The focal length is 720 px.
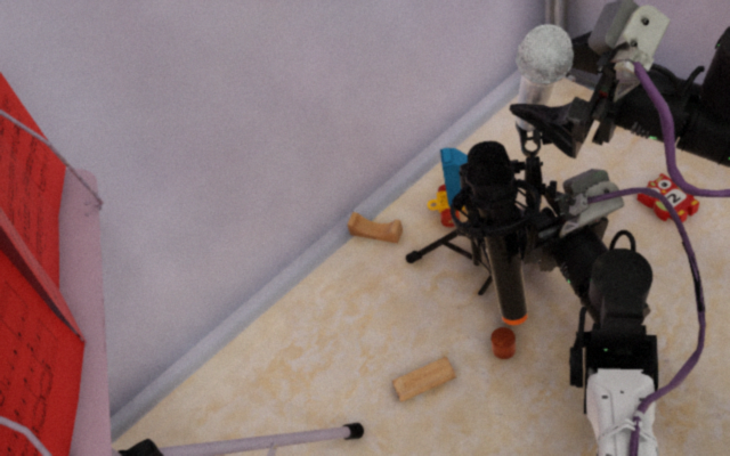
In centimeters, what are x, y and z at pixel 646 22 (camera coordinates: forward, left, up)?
(55.9, -21.8, 15.9)

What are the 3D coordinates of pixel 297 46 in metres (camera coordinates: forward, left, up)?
(0.872, 0.082, 0.220)

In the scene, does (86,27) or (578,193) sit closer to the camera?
(86,27)

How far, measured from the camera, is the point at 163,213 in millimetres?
857

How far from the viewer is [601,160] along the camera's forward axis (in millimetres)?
1078

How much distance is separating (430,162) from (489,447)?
0.471 meters

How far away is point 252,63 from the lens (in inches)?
33.01

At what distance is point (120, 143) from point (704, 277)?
72.8 cm

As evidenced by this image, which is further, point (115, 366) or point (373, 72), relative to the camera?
point (373, 72)

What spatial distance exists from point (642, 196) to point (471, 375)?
35.5 centimetres

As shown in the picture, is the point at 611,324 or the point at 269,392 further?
the point at 269,392

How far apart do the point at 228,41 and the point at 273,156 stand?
0.592 feet

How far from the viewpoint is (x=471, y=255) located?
99.0cm

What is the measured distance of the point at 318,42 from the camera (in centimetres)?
89.4

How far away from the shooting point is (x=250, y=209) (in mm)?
955

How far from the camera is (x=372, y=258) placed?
3.437 feet

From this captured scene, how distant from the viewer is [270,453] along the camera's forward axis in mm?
752
